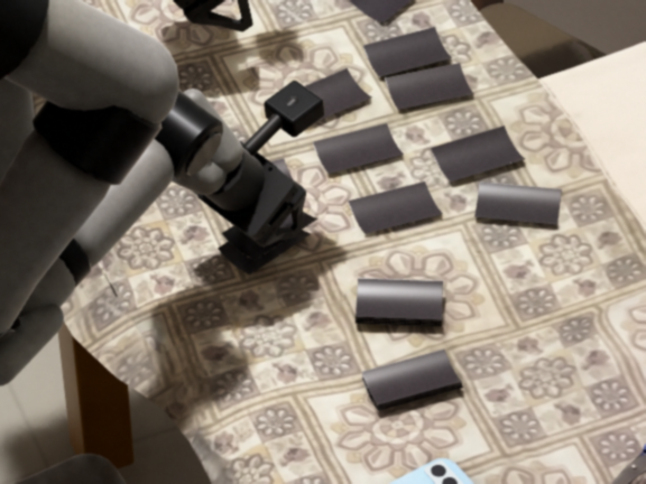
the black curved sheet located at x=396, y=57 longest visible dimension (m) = 0.08
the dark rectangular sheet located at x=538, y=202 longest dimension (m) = 0.08
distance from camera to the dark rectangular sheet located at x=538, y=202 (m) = 2.59
